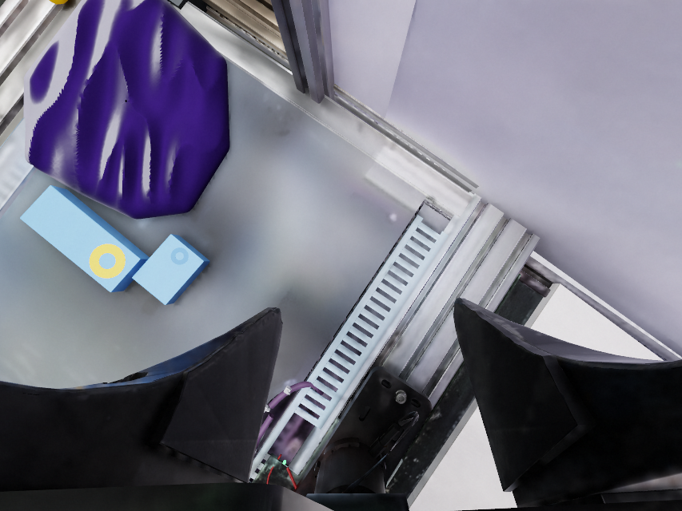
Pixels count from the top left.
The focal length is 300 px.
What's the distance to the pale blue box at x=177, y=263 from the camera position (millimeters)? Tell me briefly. Roughly 302 millimetres.
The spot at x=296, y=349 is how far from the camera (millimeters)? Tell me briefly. Looks like 310 millimetres.
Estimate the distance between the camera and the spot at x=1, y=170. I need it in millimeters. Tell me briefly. Approximately 321 millimetres.
